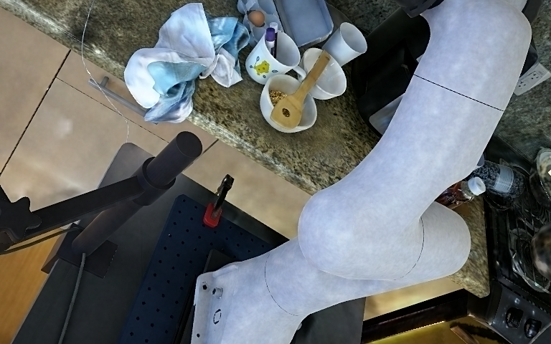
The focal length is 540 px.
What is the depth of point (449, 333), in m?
1.52
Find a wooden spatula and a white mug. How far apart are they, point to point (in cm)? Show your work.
Wooden spatula: pixel (294, 99), depth ≈ 111.1 cm
White mug: pixel (265, 63), depth ≈ 111.7 cm
Gap across the image ≈ 9.7 cm
Depth gap = 111.7 - 111.1 = 0.6 cm
Total distance = √(gap across the image² + depth gap²) = √(9.7² + 0.6²) = 9.7 cm
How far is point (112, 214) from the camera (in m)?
0.71
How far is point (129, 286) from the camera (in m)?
0.85
